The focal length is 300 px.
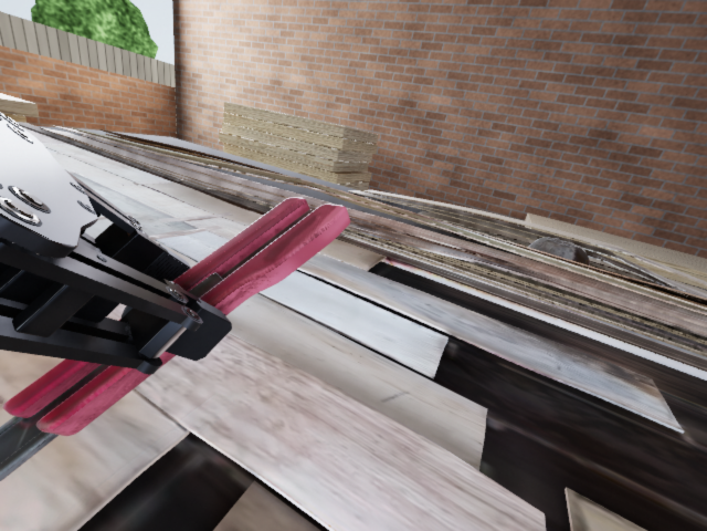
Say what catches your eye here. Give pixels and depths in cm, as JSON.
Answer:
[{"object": "tan wood strip", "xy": [203, 204], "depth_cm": 59.9}, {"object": "red utility knife", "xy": [262, 258], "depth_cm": 12.5}]

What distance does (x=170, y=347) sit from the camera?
9.8 cm

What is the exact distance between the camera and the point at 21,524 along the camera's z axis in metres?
0.129

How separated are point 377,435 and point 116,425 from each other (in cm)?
15.0

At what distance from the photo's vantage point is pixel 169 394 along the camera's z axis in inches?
7.66

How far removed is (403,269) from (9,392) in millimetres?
437

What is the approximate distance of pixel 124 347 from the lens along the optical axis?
7.8cm

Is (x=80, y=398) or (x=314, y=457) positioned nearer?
(x=80, y=398)

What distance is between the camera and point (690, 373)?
368 mm

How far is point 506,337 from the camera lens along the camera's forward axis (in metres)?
0.343

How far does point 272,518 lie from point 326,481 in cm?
3.0

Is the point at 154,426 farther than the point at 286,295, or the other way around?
the point at 286,295

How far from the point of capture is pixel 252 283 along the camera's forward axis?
12.1 cm

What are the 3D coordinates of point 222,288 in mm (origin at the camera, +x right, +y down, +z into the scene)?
(-51, 9, 119)

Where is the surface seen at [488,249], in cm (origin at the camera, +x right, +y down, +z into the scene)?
(22.6, -2.7, 50.6)

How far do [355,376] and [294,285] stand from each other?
156 millimetres

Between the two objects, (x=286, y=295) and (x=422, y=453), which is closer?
(x=422, y=453)

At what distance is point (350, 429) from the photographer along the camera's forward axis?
0.612ft
